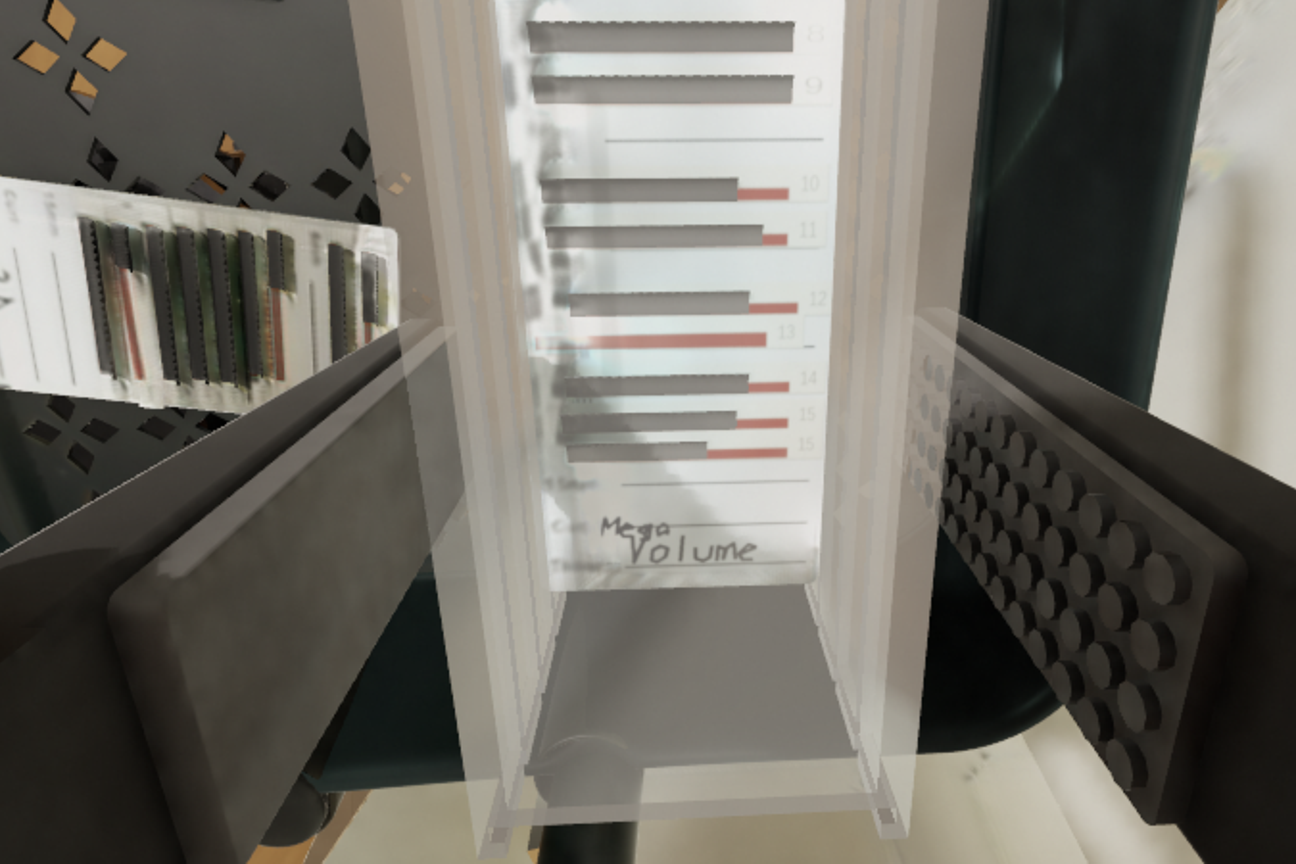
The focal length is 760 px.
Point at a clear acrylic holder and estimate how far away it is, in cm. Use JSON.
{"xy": [576, 233], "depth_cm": 7.4}
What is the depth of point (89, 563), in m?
0.042
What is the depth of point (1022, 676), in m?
0.163
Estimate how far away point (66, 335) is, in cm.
18.2
